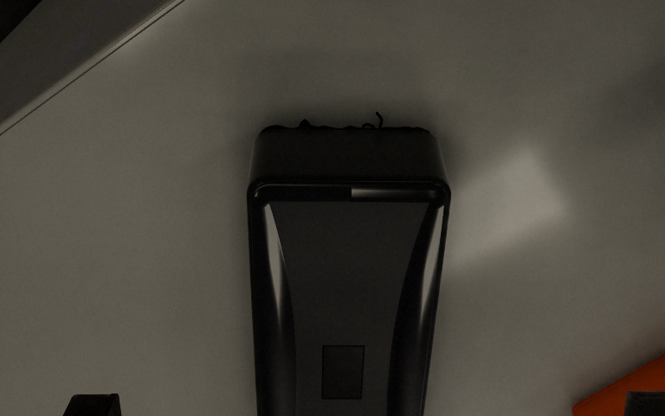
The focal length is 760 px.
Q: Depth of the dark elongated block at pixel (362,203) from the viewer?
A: 0.177 meters.
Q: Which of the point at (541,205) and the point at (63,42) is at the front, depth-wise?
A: The point at (541,205).
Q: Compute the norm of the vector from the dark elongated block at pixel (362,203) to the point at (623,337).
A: 0.112 meters.
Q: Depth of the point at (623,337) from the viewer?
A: 0.238 meters.
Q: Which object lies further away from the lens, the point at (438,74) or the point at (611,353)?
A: The point at (611,353).
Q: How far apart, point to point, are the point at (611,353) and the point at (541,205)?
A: 0.064 meters.
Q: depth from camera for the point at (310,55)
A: 0.187 meters.
